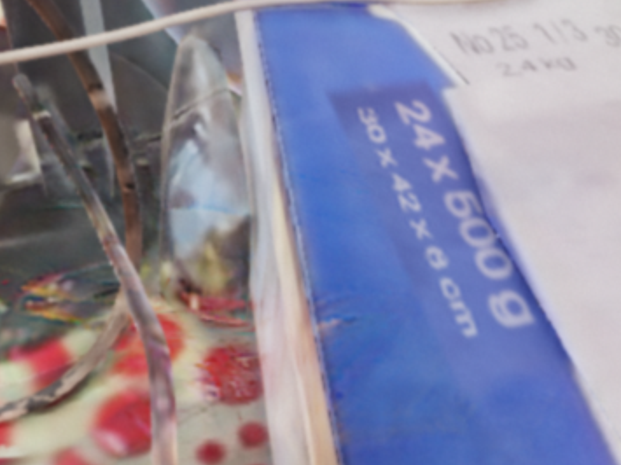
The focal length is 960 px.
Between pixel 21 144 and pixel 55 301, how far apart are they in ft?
0.34

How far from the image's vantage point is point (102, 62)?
49.5 centimetres

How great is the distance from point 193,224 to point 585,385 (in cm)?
27.3

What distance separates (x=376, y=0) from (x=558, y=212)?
10.7 cm

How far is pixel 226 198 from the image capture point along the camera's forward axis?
0.46m

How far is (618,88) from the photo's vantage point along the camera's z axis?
317 millimetres

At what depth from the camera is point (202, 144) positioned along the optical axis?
18.76 inches

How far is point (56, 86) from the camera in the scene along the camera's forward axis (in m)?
0.45

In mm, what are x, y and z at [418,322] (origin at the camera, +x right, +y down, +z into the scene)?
(27, 22, 239)

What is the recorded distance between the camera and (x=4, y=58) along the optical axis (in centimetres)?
29.4

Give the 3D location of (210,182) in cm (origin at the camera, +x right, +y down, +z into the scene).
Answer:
(-4.8, -2.4, 46.7)

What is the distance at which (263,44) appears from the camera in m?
0.31

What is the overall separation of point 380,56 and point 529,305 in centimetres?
10.9

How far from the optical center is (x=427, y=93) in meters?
0.30
